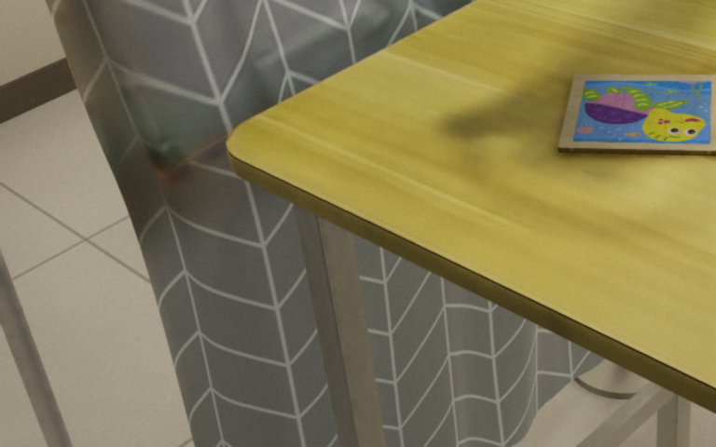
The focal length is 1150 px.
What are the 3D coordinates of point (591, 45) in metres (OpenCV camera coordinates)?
(0.185, -0.142, 0.911)

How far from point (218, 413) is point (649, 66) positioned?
19.84 inches

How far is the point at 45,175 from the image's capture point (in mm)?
2390

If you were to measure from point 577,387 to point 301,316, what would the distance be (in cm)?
75.3

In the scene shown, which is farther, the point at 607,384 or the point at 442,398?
the point at 607,384

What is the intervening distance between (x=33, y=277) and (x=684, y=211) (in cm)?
158.6

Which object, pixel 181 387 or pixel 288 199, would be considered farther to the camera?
pixel 181 387

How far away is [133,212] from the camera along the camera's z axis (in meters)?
0.957

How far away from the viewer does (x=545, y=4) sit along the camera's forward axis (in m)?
0.987

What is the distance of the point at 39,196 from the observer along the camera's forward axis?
231.9 cm

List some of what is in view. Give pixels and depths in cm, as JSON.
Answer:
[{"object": "sea turtle puzzle board", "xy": [573, 114], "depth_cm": 81.3}]

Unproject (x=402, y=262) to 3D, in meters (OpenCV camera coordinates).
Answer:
(0.044, 0.038, 1.133)

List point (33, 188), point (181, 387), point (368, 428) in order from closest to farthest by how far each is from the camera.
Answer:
point (368, 428), point (181, 387), point (33, 188)

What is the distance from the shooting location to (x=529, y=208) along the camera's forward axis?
0.730 meters

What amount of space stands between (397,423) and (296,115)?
0.482 meters

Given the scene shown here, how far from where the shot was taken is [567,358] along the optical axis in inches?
57.26

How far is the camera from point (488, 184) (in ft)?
2.489

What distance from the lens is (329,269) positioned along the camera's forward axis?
2.929 ft
